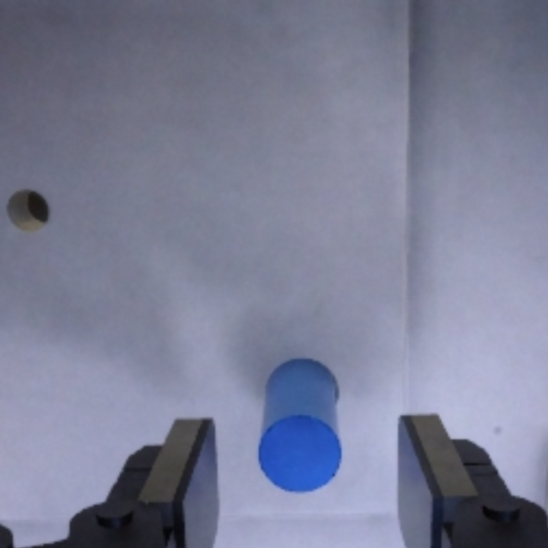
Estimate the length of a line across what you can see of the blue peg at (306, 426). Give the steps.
Real span ≈ 1.5 cm
Edge pixels: (260, 426), (338, 426)
Apparent span = 338 - 260 = 78 px
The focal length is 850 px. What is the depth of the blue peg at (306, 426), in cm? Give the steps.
Depth = focal length × real span / apparent span = 850 × 1.5 / 78 = 16.3 cm
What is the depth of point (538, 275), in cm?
20.3
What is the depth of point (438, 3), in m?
0.187
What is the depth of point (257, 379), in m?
0.197
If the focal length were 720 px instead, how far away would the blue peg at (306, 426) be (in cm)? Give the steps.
Depth = focal length × real span / apparent span = 720 × 1.5 / 78 = 13.8 cm
